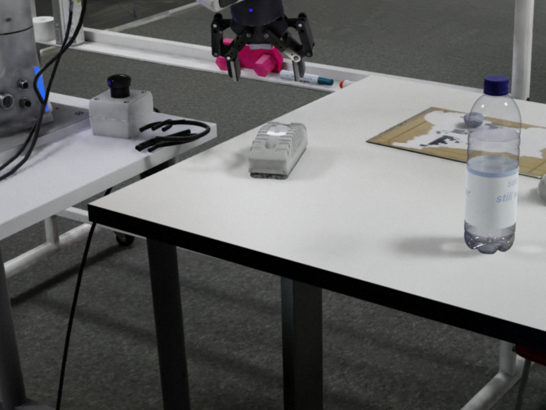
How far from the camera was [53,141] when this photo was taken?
1854mm

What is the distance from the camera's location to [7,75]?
1852 mm

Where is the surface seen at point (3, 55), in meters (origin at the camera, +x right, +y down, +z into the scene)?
(-0.413, -0.228, 1.852)

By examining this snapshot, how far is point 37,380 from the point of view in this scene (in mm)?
2675

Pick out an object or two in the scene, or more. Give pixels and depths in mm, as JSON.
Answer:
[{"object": "water bottle", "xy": [504, 126], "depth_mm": 1407}, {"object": "emergency stop box", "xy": [125, 116], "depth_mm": 1840}, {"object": "grey whiteboard eraser", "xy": [267, 153], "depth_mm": 1727}, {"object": "brown board", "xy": [427, 127], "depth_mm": 1923}]

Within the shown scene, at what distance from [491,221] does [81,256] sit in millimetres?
2000

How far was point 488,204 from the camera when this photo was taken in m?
1.444

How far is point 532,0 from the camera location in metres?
2.153

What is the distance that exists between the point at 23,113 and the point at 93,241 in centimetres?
151.7

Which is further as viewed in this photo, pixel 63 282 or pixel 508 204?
pixel 63 282

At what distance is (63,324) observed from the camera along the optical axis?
292.0 centimetres

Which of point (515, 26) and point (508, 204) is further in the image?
point (515, 26)

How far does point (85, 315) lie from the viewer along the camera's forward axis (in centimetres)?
295.9

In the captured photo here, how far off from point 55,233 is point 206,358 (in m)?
0.611

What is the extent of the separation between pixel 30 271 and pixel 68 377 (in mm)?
588

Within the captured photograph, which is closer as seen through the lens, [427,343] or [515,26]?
[515,26]

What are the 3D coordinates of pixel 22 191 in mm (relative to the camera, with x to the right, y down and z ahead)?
(-344, -19, 1662)

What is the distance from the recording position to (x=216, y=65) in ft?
8.444
